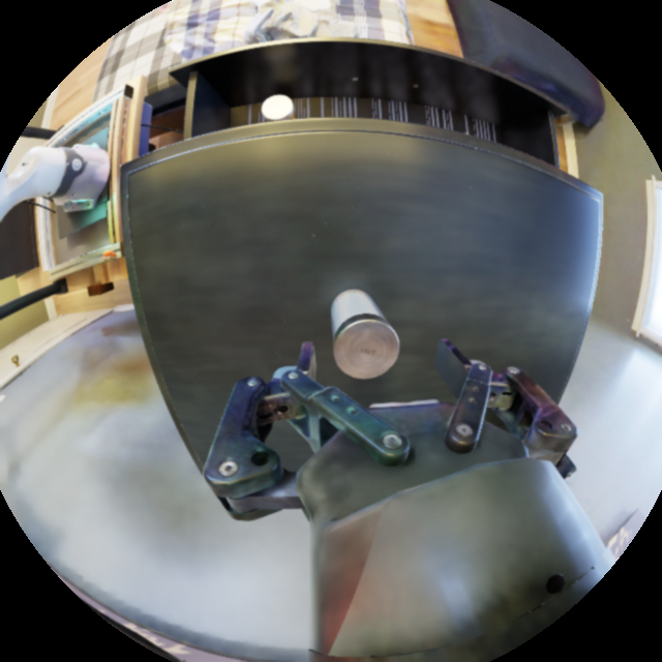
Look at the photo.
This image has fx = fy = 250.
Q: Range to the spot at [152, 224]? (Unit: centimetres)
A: 20.5
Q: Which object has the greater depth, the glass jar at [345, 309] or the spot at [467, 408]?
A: glass jar at [345, 309]
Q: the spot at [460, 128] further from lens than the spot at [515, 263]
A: yes
